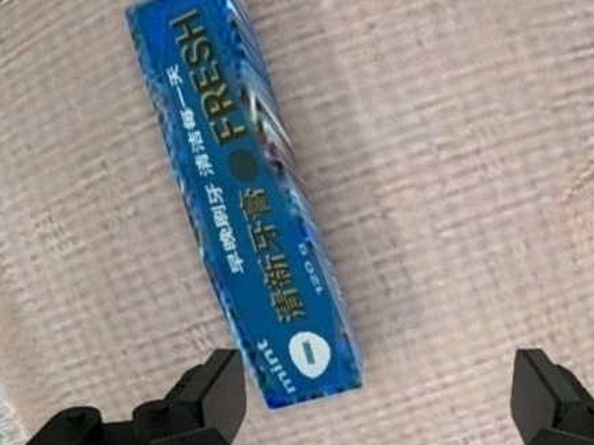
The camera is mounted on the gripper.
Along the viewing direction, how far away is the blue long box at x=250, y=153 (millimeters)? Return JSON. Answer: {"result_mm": 236}
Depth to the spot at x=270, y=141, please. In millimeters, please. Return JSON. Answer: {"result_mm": 235}
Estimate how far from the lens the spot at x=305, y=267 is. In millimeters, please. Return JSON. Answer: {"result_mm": 238}
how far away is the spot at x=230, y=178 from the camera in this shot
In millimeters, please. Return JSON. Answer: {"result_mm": 242}
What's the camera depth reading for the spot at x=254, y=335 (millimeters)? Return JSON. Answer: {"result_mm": 245}
